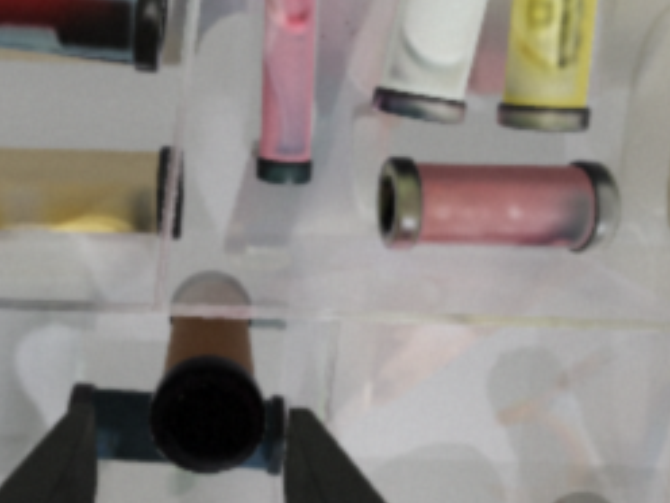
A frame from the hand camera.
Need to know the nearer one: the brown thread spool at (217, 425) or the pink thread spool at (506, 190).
Looks like the brown thread spool.
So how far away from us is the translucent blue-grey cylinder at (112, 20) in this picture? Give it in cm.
Roughly 12.7 centimeters from the viewpoint.
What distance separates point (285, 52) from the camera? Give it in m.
That's 0.143 meters.
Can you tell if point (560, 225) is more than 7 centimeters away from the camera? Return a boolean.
true
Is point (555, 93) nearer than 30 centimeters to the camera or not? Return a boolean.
true
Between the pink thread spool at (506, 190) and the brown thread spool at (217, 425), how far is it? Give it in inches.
I'd say 2.9 inches.
